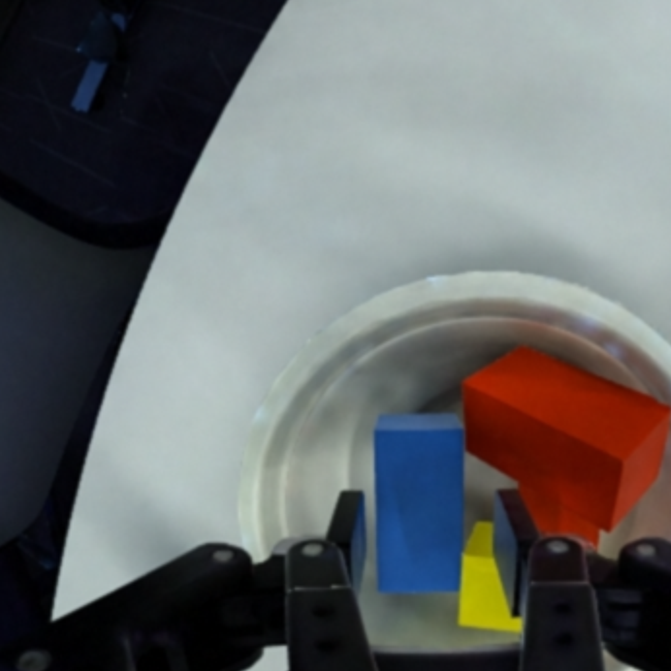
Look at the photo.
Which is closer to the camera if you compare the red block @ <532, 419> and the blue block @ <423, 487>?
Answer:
The red block is closest.
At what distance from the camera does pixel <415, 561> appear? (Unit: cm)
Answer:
Estimated at 17.0 cm.
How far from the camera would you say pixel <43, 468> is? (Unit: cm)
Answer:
That's 52.4 cm.
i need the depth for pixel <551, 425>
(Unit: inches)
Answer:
About 5.4 in.
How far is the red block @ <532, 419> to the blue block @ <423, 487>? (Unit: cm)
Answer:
Close to 4.6 cm.
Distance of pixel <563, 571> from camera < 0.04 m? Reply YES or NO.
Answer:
NO
